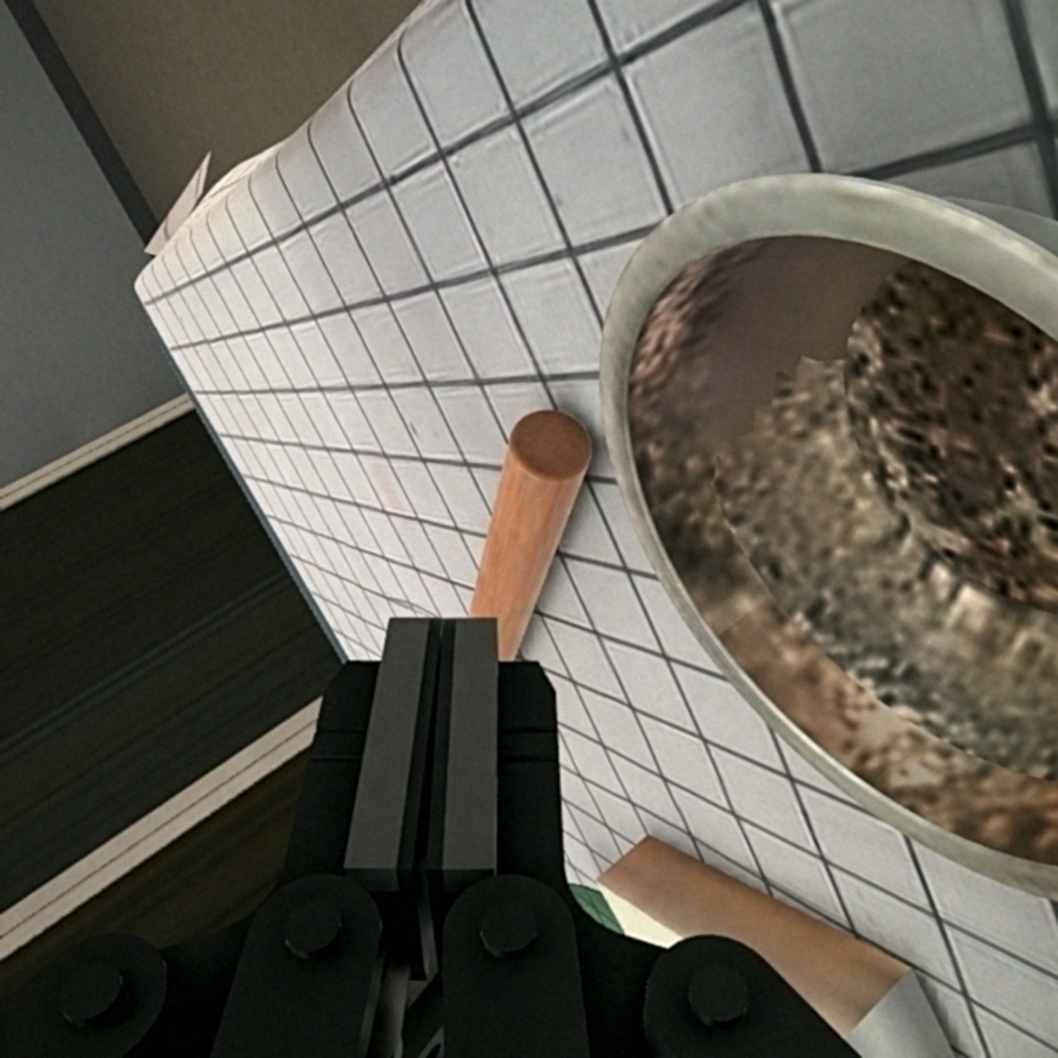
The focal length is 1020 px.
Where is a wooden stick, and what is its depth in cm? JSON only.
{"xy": [518, 514], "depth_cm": 34.6}
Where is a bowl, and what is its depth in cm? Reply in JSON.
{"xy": [679, 289], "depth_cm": 17.9}
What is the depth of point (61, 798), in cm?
122.6
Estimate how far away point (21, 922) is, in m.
1.155
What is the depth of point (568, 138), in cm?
25.9
